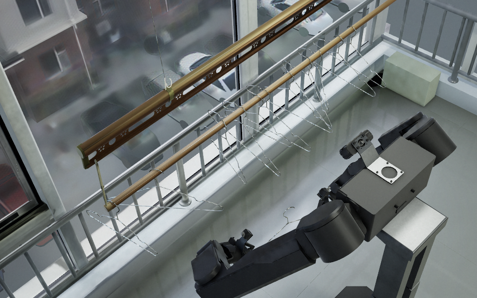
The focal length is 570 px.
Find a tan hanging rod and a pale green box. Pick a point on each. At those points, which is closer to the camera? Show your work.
Tan hanging rod: at (180, 154), depth ≈ 181.9 cm
Pale green box: at (410, 72), depth ≈ 344.2 cm
Compare the depths: 181.9 < 344.2
Answer: tan hanging rod
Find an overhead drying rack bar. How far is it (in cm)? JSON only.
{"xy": [162, 97], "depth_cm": 159.2}
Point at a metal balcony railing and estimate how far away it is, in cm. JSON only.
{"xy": [111, 248], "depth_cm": 266.3}
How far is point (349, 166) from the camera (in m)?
2.001
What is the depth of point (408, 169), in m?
1.422
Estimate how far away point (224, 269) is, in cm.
148.8
